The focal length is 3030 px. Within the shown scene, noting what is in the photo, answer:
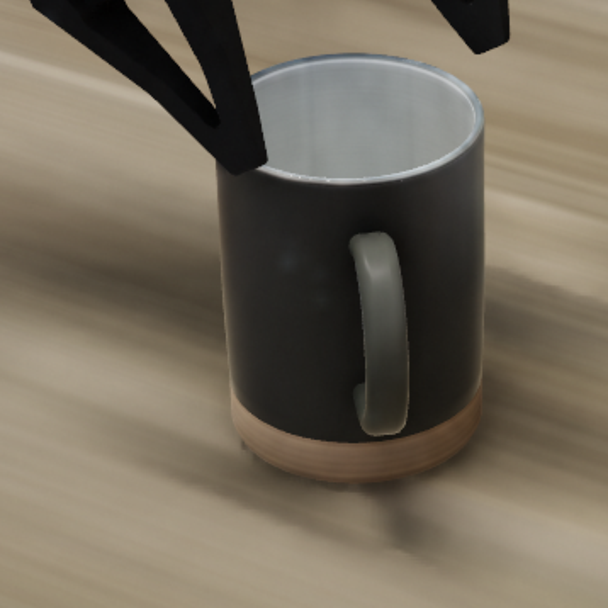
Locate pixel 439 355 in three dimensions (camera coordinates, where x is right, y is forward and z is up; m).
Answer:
(0.039, 0.881, -0.015)

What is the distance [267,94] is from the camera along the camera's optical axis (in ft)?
2.964

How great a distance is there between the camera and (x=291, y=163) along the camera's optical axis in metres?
0.921

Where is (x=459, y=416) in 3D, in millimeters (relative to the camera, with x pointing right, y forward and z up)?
(46, 901, -33)

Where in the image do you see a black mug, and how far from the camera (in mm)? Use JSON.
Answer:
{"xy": [365, 326], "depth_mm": 833}

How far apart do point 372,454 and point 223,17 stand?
0.494ft

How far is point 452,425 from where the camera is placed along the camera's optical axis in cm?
90.0

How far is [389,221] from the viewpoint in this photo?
2.787 feet

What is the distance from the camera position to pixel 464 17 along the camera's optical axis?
2.947ft

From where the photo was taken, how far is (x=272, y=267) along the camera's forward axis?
34.06 inches

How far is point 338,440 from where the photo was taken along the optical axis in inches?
34.97

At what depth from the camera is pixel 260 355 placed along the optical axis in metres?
0.886
